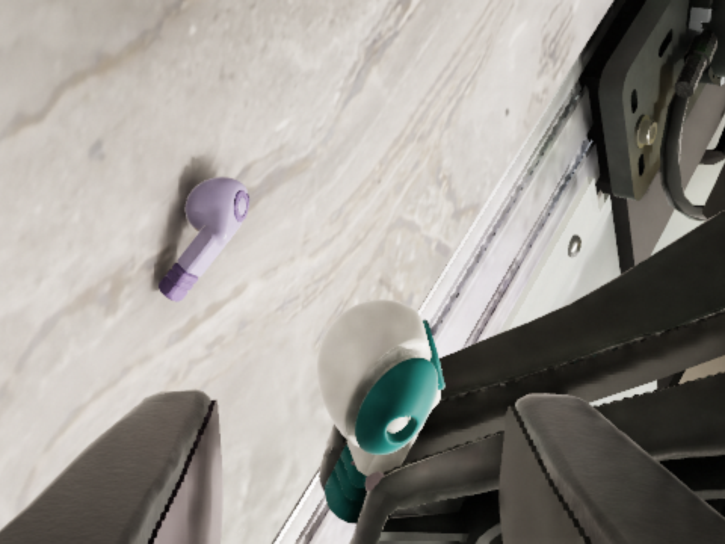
What's the camera depth reading for the point at [390, 543]? -> 5.0 inches from the camera.
Compared to the point at [404, 416], how much farther from the lens is the point at [319, 239]? -> Around 7.9 inches deeper.
At what distance from the camera does the point at [663, 541] appear? -> The depth is 2.4 inches.
